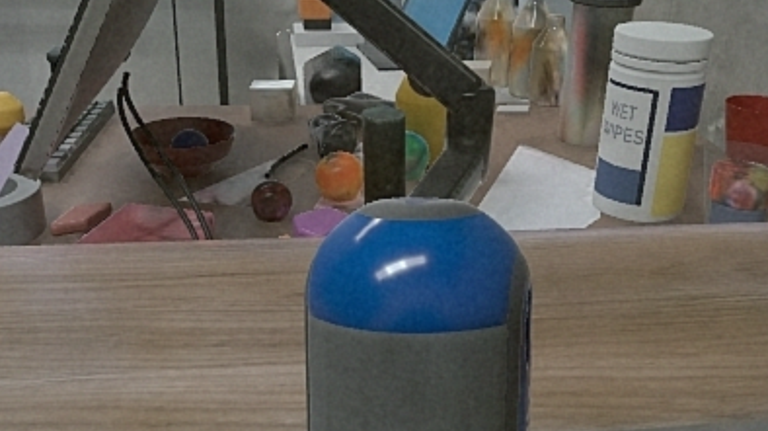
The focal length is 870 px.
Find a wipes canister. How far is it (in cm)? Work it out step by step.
Location: (655, 112)
Edges: (637, 222), (665, 23)
Apparent size = sqrt((665 - 637)**2 + (222 - 23)**2) = 201 px
Real size ~ 22.1 cm
Depth = focal length * real size / apparent size = 870 * 22.1 / 201 = 95.7 cm
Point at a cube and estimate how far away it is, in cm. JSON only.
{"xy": [279, 102], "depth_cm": 127.2}
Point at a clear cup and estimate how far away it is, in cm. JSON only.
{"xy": [726, 205], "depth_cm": 92.0}
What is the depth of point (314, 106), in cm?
136.0
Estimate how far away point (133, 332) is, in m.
0.508
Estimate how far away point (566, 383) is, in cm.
47.5
